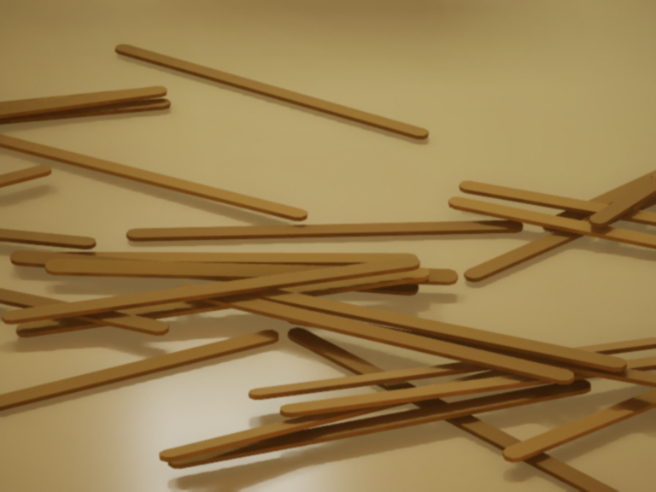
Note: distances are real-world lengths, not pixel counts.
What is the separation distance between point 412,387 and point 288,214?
0.279ft

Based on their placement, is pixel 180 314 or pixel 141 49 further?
pixel 141 49

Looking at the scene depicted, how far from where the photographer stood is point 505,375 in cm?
63.0

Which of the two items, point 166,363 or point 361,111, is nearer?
point 166,363

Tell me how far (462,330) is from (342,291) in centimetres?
4.0

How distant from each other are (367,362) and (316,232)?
0.211ft

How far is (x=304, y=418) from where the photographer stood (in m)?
0.607

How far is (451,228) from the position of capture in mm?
695

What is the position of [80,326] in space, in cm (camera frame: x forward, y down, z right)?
(64.8, 2.0, -6.3)

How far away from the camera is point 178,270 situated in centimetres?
66.7

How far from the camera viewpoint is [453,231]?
694 mm

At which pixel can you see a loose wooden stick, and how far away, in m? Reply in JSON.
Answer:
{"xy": [254, 447], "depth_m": 0.600}

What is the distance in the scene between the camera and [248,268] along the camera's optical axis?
66.8cm

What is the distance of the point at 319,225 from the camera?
694mm

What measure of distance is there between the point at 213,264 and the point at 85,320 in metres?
0.041

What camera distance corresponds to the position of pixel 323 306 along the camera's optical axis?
25.46 inches

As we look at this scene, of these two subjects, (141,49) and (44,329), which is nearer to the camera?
(44,329)

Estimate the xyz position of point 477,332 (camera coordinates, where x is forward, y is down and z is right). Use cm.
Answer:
(63.3, 2.1, 3.7)
